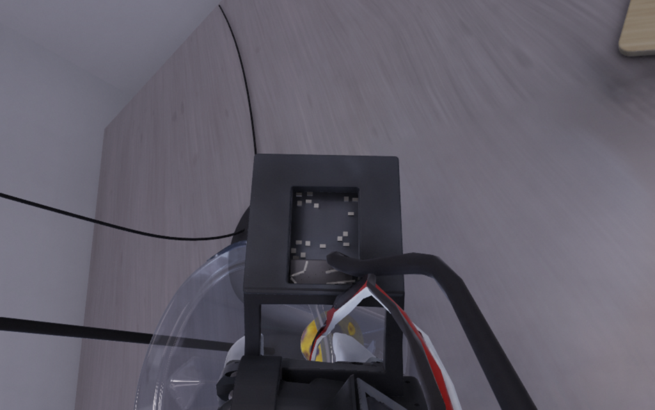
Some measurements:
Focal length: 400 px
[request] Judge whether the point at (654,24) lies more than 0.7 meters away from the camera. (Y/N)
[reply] N
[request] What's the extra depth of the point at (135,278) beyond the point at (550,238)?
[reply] The point at (135,278) is 0.414 meters farther back.
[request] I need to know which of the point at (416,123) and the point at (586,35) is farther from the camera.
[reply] The point at (416,123) is farther.
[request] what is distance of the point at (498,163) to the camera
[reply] Its depth is about 0.402 meters.
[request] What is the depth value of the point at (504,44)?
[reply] Estimated at 0.445 meters.
